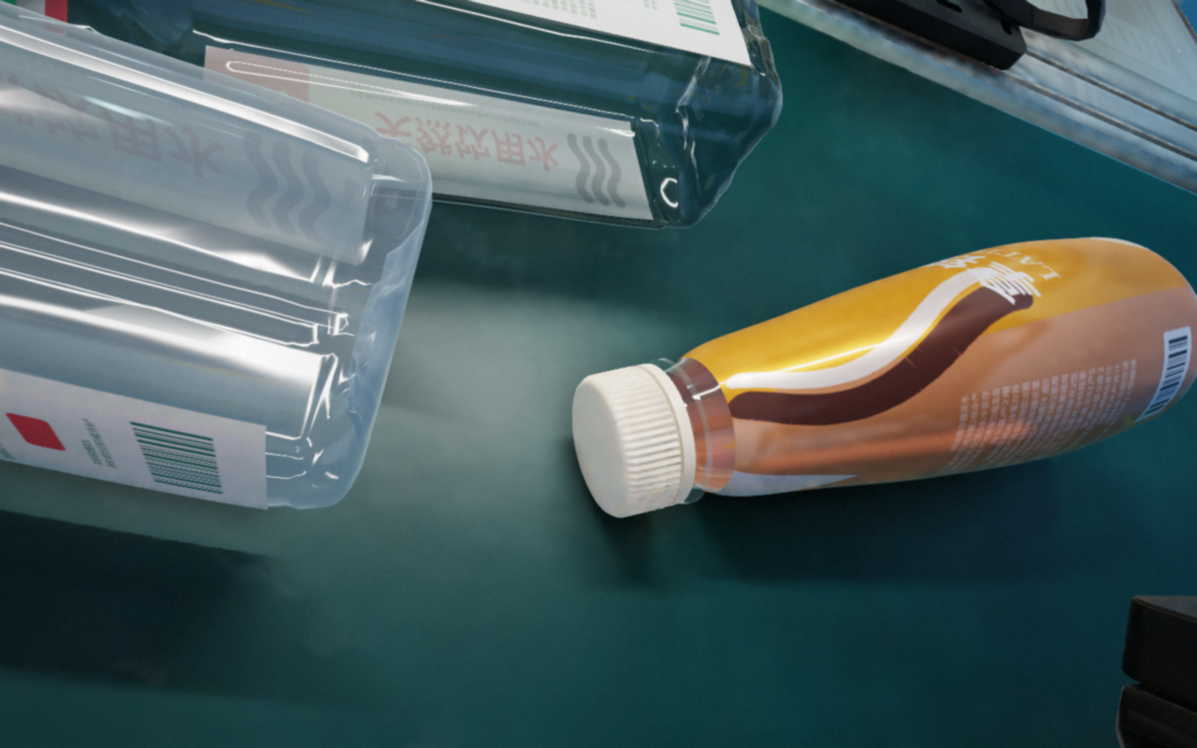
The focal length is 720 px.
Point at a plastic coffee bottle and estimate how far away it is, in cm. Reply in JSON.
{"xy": [787, 419], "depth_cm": 14.5}
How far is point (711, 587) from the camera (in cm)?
16.2
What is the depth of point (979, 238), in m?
0.269
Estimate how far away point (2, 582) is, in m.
0.115
